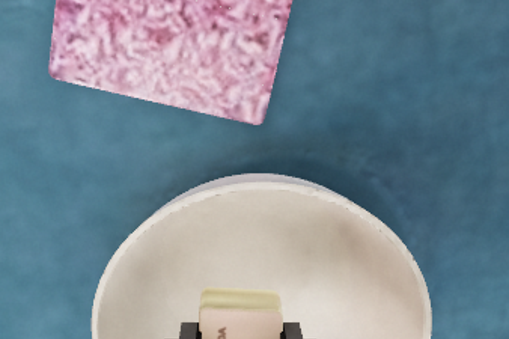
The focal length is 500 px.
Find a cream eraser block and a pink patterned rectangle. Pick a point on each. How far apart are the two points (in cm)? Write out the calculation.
Cream eraser block: pixel (229, 338), depth ≈ 15.1 cm
Pink patterned rectangle: pixel (178, 59), depth ≈ 19.2 cm
Offset in the image plane ≈ 9.6 cm
Depth offset = 19.2 − 15.1 = 4.1 cm
Distance = √(offset in the image plane² + depth offset²) = √(9.6² + 4.1²) = 10.4 cm
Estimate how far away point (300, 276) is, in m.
0.22
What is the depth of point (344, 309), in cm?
21.4
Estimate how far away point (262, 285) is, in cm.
22.3
